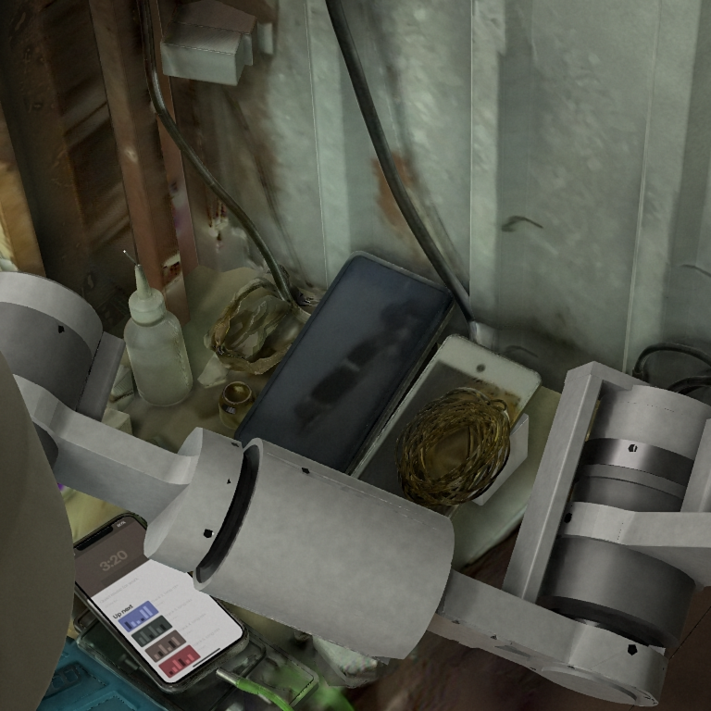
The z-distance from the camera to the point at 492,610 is 78.9 centimetres.
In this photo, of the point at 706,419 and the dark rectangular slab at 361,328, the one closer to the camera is the point at 706,419.
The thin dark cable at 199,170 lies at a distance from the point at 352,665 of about 32.5 centimetres.
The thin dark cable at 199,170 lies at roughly 113.4 centimetres from the camera.
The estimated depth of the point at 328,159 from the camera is 115.0 centimetres.
